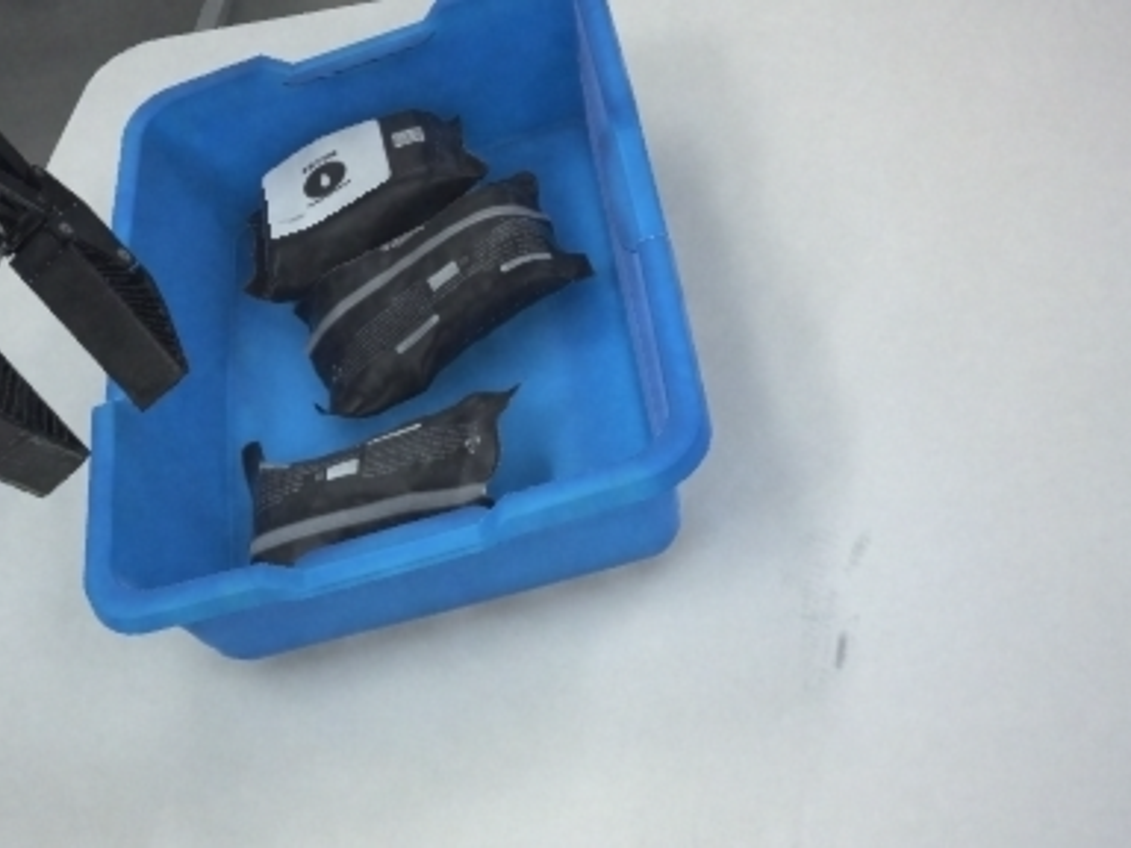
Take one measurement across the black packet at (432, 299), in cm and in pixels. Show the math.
Real span ≈ 12.5 cm
Edges: (312, 367), (556, 230)
Span in pixels = √((556 − 312)² + (367 − 230)²) = 280 px
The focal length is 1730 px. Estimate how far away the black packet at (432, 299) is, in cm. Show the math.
Distance from the camera = focal length × real span / span in pixels = 1730 × 12.5 / 280 = 77.2 cm
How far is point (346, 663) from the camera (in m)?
0.681
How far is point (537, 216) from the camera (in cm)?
77.1
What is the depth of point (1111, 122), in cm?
72.6
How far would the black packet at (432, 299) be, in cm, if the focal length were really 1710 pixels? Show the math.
Distance from the camera = focal length × real span / span in pixels = 1710 × 12.5 / 280 = 76.3 cm
